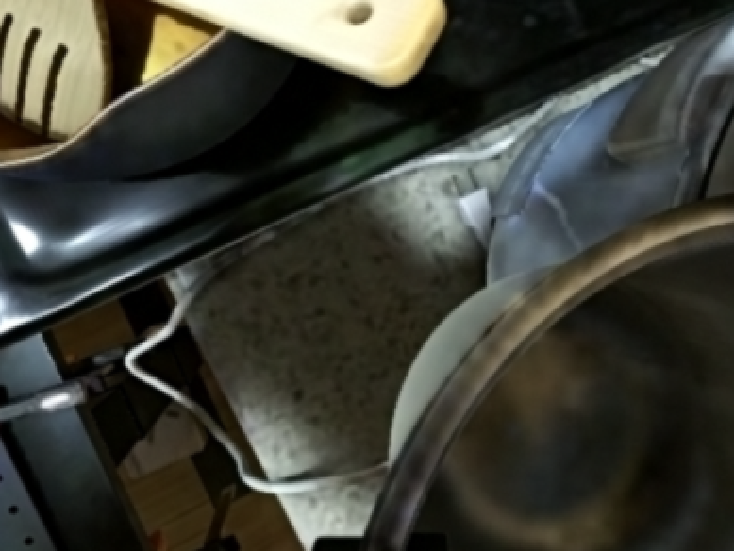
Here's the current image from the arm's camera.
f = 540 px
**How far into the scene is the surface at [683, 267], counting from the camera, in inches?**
About 3.7 in.

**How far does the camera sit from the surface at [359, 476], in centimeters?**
31.9 cm.

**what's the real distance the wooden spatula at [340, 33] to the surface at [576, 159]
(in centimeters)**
15.7 cm

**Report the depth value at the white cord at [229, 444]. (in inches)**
The camera is 16.7 in from the white cord at [229, 444].

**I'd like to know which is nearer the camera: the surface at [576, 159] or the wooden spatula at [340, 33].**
Closer: the wooden spatula at [340, 33]

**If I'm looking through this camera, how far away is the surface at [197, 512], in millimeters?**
Close to 1213 mm.

